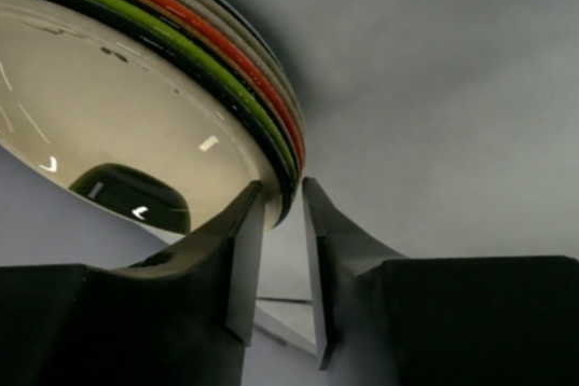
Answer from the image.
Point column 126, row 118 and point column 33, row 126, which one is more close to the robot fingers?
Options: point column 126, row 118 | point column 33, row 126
point column 126, row 118
